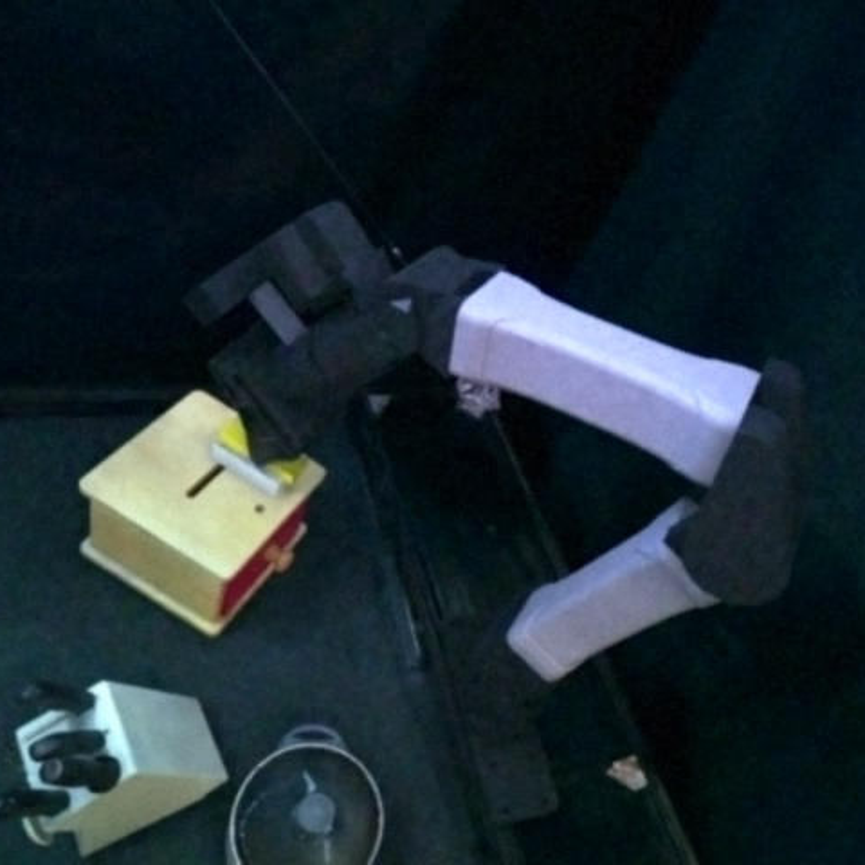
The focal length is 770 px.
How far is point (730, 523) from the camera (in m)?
0.445
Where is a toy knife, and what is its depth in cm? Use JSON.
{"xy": [76, 703], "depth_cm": 49.6}
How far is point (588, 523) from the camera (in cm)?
95.4
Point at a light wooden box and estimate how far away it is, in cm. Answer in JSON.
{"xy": [137, 525], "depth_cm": 63.2}
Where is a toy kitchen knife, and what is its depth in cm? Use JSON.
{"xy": [72, 748], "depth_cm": 47.0}
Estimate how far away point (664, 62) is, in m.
0.707
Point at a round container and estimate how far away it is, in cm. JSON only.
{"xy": [296, 741], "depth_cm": 62.7}
